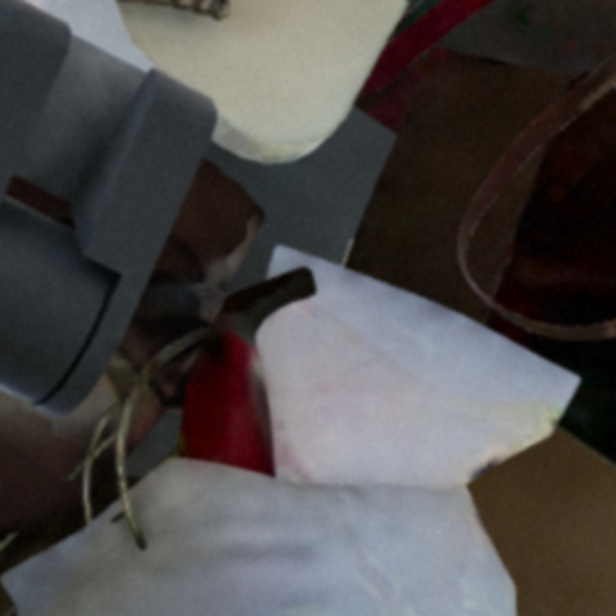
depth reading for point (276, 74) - 2.10 m.
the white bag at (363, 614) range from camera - 2.39 m.
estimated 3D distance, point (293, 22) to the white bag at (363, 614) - 0.41 m.
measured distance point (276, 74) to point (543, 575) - 0.58 m.
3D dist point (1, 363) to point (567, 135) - 1.19 m.
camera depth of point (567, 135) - 2.71 m.
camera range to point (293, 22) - 2.12 m.
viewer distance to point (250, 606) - 2.39 m.
